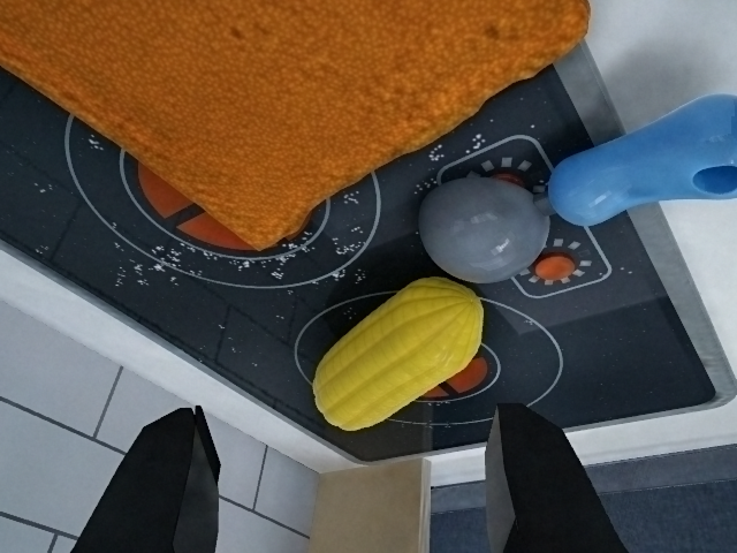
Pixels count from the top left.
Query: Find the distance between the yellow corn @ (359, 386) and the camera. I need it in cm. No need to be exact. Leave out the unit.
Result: 20
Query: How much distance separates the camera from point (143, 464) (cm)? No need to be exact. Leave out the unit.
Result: 10
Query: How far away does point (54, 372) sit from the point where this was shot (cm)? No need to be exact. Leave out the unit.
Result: 25
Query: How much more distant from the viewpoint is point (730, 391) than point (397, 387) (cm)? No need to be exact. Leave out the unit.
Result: 4
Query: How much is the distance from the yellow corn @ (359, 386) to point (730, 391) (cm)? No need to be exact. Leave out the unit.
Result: 15
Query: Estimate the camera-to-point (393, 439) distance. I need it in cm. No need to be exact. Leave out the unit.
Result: 30
